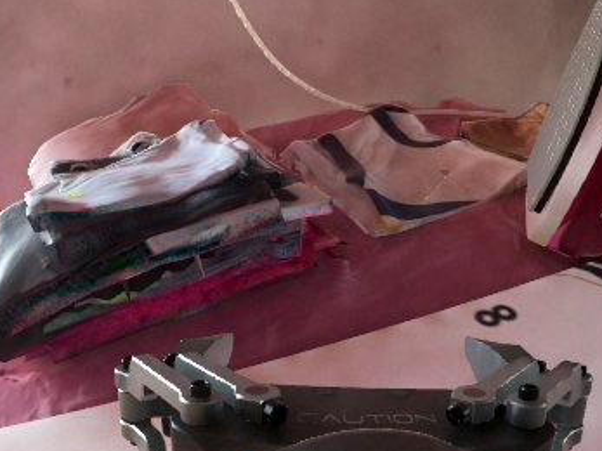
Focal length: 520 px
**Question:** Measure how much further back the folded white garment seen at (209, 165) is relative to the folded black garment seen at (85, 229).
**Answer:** The depth of the folded white garment seen at (209, 165) minus the depth of the folded black garment seen at (85, 229) comes out to 7.5 centimeters.

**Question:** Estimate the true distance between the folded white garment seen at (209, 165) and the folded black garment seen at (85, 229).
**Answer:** The real-world distance between the folded white garment seen at (209, 165) and the folded black garment seen at (85, 229) is approximately 10.9 centimeters.

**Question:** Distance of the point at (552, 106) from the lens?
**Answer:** The range from the camera to the point at (552, 106) is 39.0 centimeters.

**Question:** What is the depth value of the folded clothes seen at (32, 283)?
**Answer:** From where the picture was taken, the folded clothes seen at (32, 283) are about 30.0 centimeters away.

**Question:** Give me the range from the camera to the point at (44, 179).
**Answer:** As far as I can tell, the point at (44, 179) is 52.7 centimeters from the camera.

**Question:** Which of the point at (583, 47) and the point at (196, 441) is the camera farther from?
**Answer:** Between the point at (583, 47) and the point at (196, 441), the greater distance from the camera belongs to the point at (583, 47).

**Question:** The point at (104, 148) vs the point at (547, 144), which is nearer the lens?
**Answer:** In this photo, of the point at (104, 148) and the point at (547, 144), the one closer to the camera is the point at (547, 144).

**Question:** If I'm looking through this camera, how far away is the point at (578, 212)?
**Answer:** In camera coordinates, the point at (578, 212) has a depth of 34.1 centimeters.

